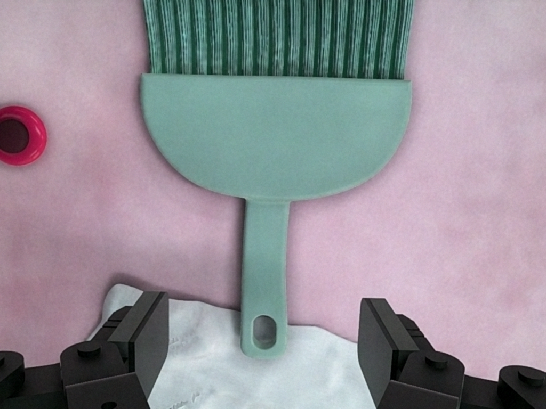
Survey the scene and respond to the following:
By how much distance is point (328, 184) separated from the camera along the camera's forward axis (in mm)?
216

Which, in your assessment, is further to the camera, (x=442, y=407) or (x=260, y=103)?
(x=260, y=103)

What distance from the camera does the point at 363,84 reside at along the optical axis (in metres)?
0.210

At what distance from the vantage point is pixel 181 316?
23.4 cm

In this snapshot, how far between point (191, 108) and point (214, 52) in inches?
1.04

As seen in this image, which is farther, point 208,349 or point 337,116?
point 208,349

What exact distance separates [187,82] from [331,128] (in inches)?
2.60

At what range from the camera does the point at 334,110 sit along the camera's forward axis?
211mm

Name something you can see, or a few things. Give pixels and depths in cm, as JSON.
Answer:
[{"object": "green brush", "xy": [290, 65], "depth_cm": 21.1}]

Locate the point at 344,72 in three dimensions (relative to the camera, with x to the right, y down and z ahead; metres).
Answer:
(0.032, -0.059, 0.216)

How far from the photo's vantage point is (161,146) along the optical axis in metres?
0.214

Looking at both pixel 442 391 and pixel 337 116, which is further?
pixel 337 116

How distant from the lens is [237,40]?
0.213 meters

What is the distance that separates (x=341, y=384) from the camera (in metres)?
0.247

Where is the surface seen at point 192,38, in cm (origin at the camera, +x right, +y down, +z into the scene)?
(-3.6, -7.4, 21.4)

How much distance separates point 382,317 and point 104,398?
78 millimetres

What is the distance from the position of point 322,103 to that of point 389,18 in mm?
47

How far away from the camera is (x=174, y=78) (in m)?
0.210
